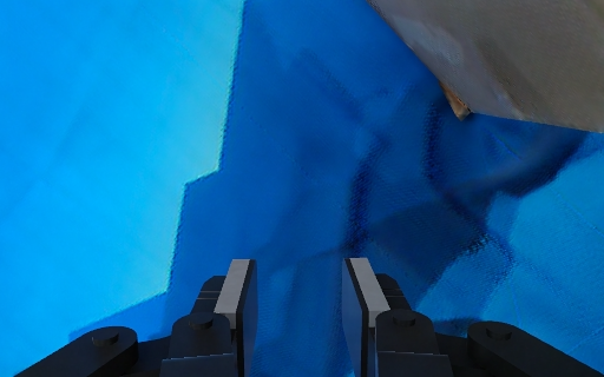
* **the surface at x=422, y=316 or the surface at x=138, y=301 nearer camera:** the surface at x=422, y=316
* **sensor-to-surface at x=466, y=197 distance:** 47 centimetres
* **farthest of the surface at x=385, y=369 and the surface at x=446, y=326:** the surface at x=446, y=326
